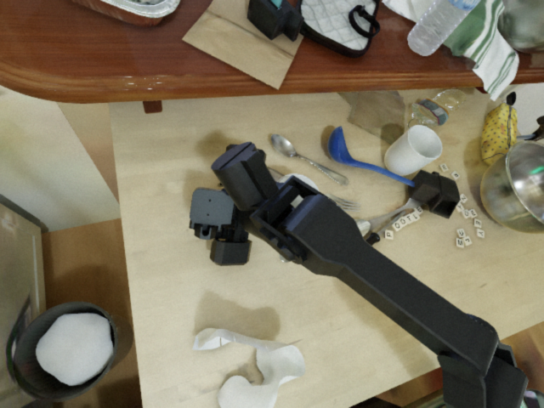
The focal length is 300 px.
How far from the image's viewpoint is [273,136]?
2.028 feet

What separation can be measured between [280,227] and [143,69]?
323mm

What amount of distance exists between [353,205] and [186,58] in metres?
0.407

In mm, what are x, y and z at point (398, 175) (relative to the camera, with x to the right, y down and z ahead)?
(280, -63, 662)

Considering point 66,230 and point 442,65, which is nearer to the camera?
point 442,65

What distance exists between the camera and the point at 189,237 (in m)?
0.526

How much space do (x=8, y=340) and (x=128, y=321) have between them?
0.474 m

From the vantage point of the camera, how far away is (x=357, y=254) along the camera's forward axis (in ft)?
0.994

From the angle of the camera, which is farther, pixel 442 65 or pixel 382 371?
pixel 442 65

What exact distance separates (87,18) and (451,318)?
0.612 meters

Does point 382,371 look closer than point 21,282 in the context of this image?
Yes

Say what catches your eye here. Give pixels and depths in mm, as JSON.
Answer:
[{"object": "brown paper", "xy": [229, 25], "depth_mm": 509}, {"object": "crumpled white sheet", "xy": [286, 367], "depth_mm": 433}, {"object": "empty crumpled plastic bottle", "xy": [427, 110], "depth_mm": 740}]

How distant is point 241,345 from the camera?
0.485 meters

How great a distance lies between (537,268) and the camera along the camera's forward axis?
701 mm

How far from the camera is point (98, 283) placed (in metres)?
1.285

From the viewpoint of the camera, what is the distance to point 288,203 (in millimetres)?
344

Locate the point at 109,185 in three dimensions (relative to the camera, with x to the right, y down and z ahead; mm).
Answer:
(-580, -65, 1064)

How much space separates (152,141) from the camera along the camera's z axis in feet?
1.882
